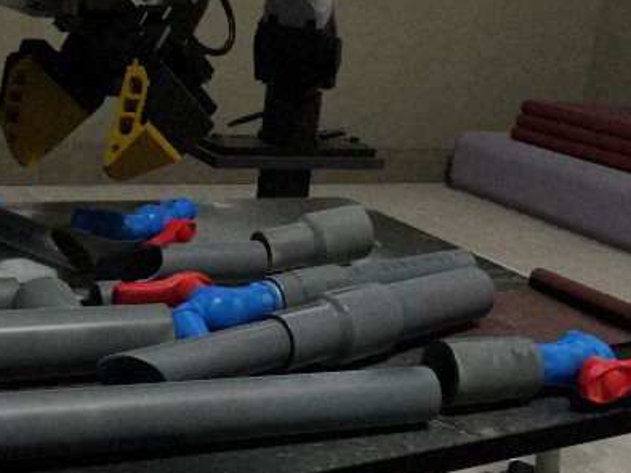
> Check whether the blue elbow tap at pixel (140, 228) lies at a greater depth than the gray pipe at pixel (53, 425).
yes
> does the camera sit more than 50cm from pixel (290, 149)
yes
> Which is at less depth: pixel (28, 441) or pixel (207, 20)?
Pretty sure it's pixel (28, 441).
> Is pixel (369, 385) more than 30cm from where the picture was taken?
yes
